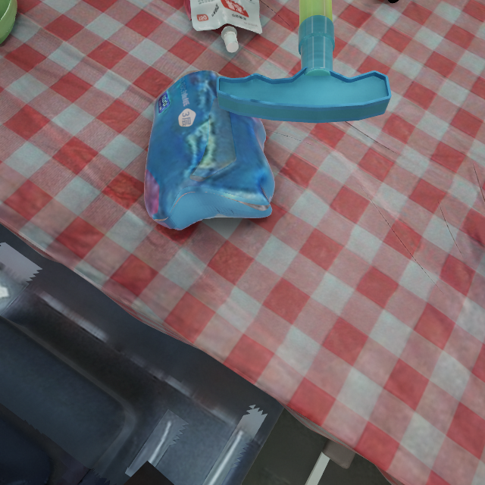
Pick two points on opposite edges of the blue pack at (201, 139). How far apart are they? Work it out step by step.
Real span ≈ 14.0 cm
Endpoints: (191, 70), (213, 217)
Apparent span = √((213 − 191)² + (217 − 70)²) = 149 px
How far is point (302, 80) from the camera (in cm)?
20.3
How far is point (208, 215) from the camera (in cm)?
38.5
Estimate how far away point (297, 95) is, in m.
0.200
